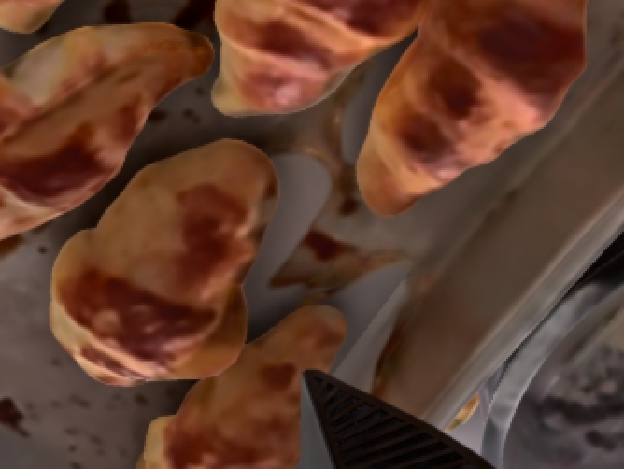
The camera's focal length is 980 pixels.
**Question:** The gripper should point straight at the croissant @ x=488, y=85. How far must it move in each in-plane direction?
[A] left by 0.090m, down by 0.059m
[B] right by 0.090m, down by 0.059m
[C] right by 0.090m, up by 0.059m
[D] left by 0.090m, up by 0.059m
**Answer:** C

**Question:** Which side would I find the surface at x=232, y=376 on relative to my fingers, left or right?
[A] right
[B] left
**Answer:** A

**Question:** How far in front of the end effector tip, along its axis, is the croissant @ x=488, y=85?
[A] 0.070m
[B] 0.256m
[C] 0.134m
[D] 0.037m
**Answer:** A

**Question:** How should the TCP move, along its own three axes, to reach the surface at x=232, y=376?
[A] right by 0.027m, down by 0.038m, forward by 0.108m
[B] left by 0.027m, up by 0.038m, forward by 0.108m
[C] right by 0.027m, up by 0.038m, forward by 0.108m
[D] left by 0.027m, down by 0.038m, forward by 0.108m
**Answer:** A

